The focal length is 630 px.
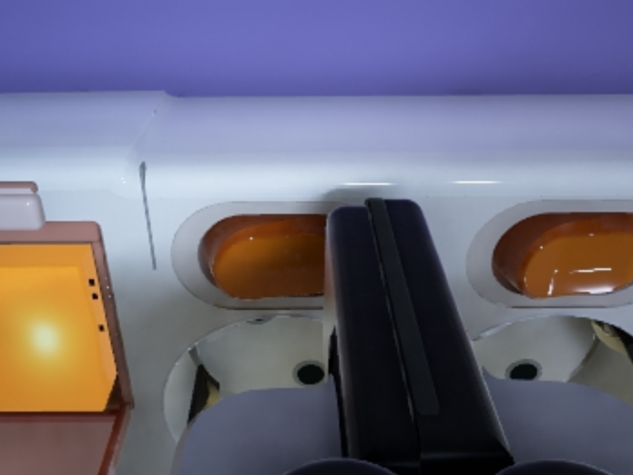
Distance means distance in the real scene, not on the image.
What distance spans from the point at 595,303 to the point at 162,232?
6.4 centimetres

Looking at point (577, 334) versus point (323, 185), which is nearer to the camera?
point (323, 185)

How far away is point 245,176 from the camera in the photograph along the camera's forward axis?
0.08m

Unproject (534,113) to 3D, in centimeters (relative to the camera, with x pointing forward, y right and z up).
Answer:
(10.7, 3.6, 2.1)

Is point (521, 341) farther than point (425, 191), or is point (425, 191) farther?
point (521, 341)

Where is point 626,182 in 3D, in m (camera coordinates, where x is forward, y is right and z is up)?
(0.085, 0.041, 0.007)

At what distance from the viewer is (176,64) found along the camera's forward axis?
4.46 inches

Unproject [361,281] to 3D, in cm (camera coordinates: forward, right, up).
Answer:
(5.9, 0.4, -0.4)

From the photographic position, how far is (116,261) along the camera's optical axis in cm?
8.8

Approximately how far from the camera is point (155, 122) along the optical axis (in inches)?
3.93

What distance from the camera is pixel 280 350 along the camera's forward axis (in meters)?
0.12

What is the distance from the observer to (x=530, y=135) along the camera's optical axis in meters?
0.10

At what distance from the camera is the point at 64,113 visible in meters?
0.10

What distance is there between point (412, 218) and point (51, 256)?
0.05m

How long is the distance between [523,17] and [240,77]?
5.1 centimetres

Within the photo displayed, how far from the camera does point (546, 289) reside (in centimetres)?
8.9

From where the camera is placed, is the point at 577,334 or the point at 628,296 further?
the point at 577,334

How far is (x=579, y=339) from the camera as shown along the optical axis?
0.12 meters

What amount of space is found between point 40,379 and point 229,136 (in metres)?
0.05

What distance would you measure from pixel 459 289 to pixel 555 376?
0.05 metres
